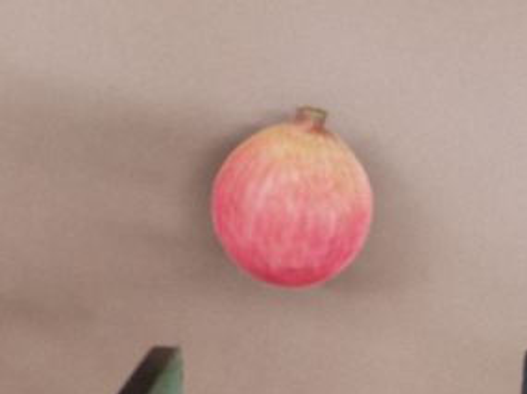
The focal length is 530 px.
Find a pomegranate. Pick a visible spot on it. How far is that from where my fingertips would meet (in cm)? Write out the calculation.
Where the fingertips would meet: at (353, 369), depth ≈ 14.4 cm
Pomegranate: at (283, 208), depth ≈ 22.0 cm
Ahead = object depth - fingertip depth = 22.0 - 14.4 = 7.6 cm
Right of the fingertips ≈ -2.3 cm
Down from the fingertips ≈ -5.1 cm
Distance = √(ahead² + right² + down²) = √(7.6² + (-2.3)² + (-5.1)²) = 9.4 cm
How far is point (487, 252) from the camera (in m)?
0.30
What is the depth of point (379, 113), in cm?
28.4
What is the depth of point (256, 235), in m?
0.23
